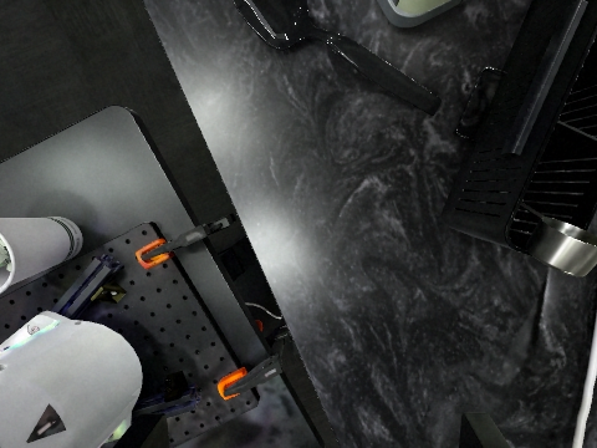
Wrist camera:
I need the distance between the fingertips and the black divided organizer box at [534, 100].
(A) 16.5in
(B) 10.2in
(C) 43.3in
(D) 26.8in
(B) 10.2in
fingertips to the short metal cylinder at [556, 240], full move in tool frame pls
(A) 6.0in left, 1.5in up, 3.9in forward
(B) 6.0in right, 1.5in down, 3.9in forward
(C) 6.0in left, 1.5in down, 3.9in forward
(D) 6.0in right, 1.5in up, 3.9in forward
(D) 6.0in right, 1.5in up, 3.9in forward
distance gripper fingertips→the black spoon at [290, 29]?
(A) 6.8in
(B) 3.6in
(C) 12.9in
(C) 12.9in
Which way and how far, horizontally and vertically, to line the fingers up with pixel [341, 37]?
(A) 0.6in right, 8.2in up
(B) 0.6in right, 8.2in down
(A) 0.6in right, 8.2in up
